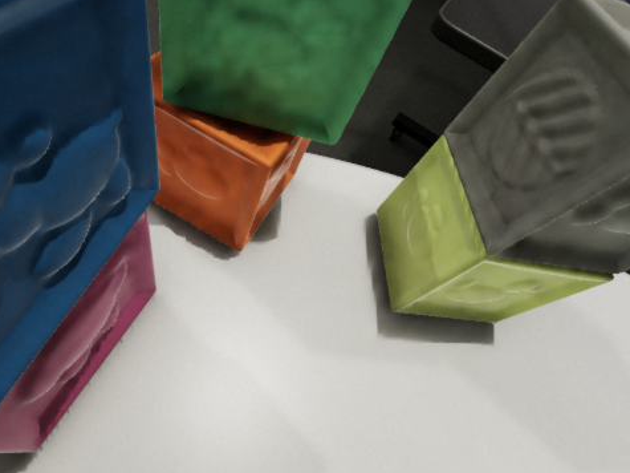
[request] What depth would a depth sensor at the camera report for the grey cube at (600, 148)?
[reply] ~0.085m.
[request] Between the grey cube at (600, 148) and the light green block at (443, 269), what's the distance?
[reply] ~0.055m.
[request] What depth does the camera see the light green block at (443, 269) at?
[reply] ~0.124m.
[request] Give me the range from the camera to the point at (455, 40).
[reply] ~0.296m.
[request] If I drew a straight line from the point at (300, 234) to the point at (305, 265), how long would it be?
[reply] ~0.015m.
